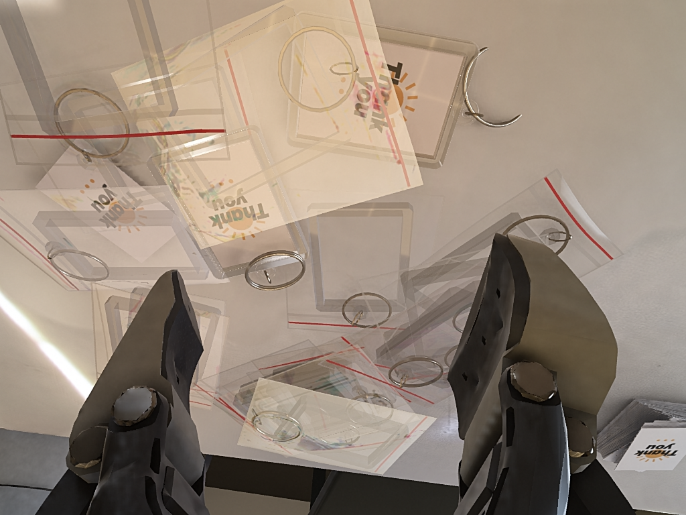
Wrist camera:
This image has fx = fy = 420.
How far should you strafe to line up with the keychain at pixel (418,41)? Right by 3.0cm.
How far in front of the tool tip does the keychain at pixel (418,41) sit along the gripper's axis, ignoring sideways offset? 5.3cm.
In the approach direction, what's the distance between the fingertips and the surface at (33,506)? 2.8cm.
How far to the side of the end effector does the surface at (638,466) lie? Right by 19.6cm.
Is the surface at (33,506) right of the gripper or left of it? Left.
How far are the fingers' ends from the surface at (621,458)? 26.5cm.
